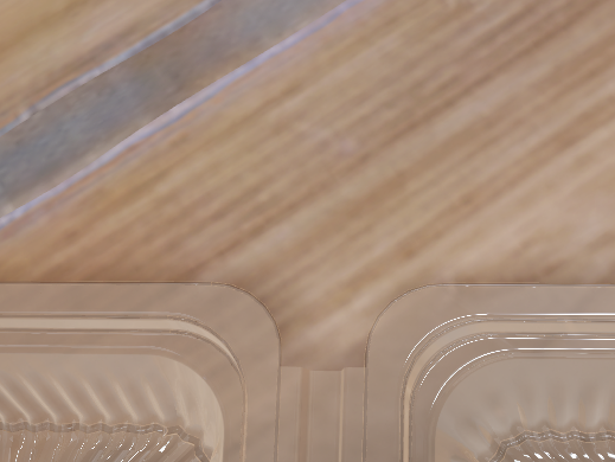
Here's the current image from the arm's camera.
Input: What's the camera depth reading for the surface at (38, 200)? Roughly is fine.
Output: Roughly 23 centimeters
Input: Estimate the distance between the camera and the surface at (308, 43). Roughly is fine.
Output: Roughly 23 centimeters
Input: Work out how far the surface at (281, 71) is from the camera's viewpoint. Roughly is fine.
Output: Roughly 23 centimeters
